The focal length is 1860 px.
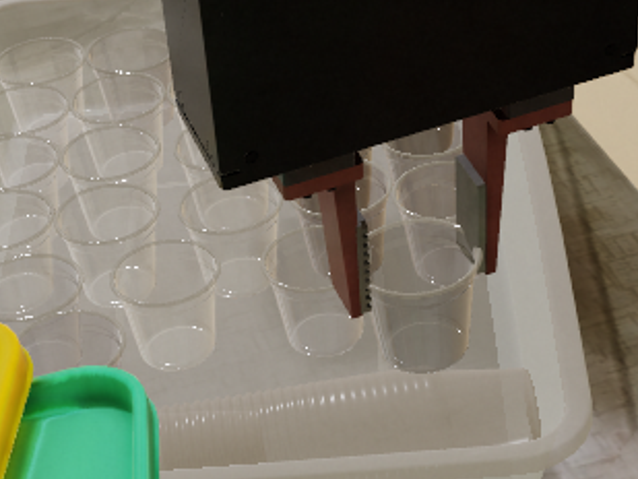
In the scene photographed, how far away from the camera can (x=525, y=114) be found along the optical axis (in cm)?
58.5

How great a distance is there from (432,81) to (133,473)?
149 millimetres

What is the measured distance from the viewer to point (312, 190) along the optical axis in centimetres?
57.1

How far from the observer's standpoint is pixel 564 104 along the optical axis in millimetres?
589

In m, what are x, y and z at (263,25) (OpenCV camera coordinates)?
(-0.016, -0.060, 0.520)

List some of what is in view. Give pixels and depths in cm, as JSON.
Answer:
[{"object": "clear plastic cup", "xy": [422, 318], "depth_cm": 62.4}]

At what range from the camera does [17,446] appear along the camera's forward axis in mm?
605

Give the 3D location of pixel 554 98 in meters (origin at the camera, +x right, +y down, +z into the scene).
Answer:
(0.074, -0.045, 0.585)

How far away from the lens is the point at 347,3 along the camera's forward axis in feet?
1.725

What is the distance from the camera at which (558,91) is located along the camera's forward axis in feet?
1.917

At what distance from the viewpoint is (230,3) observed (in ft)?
1.674

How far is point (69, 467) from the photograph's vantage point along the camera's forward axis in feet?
1.942

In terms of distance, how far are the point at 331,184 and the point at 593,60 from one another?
0.091m
